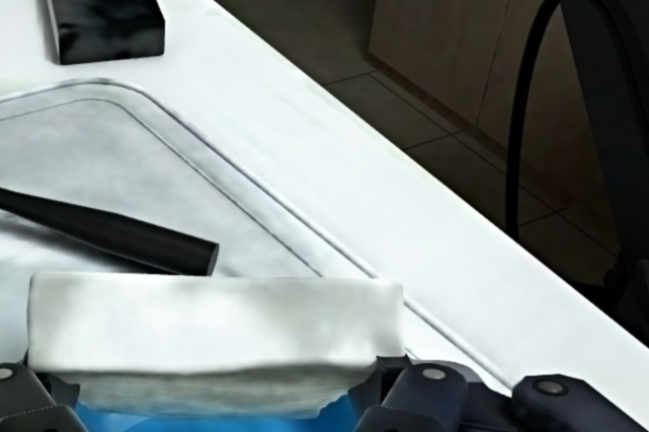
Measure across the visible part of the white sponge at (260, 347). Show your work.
Actual span ≈ 7.1 cm
Edge pixels: (28, 343), (404, 351)
Span in the image = √((404 - 28)² + (351 - 343)²) = 376 px
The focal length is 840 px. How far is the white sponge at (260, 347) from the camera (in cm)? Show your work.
Depth = focal length × actual span / span in the image = 840 × 7.1 / 376 = 15.9 cm
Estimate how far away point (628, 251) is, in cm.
66.0
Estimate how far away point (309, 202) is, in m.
0.418
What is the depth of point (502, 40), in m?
1.937
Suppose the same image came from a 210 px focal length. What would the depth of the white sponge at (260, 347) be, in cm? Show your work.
Depth = focal length × actual span / span in the image = 210 × 7.1 / 376 = 4.0 cm
